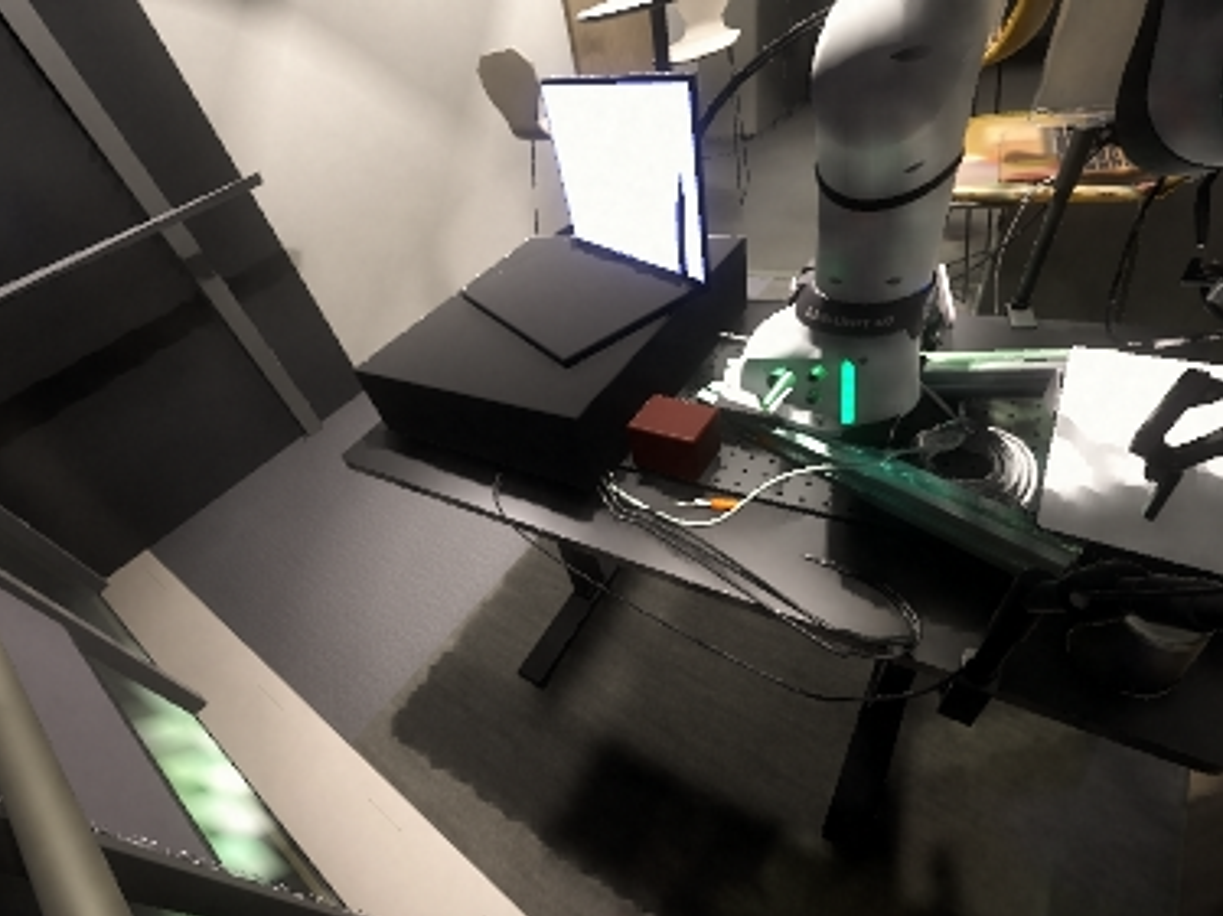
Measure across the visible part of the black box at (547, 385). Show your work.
Physical size ≈ 53.0 cm
Opposite edges: (385, 422), (713, 349)
Size in the image = √((713 - 385)² + (422 - 349)²) = 336 px
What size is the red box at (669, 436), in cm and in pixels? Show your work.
Physical size ≈ 12.0 cm
Opposite edges: (626, 427), (720, 448)
Size in the image = √((720 - 626)² + (448 - 427)²) = 96 px
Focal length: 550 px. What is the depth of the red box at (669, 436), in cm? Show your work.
Depth = focal length · physical size / size in the image = 550 · 12.0 / 96 = 68.8 cm
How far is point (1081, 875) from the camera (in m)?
0.921
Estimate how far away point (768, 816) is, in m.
1.083
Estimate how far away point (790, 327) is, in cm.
61.1
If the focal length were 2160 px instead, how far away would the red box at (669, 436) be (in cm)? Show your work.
Depth = focal length · physical size / size in the image = 2160 · 12.0 / 96 = 270.0 cm
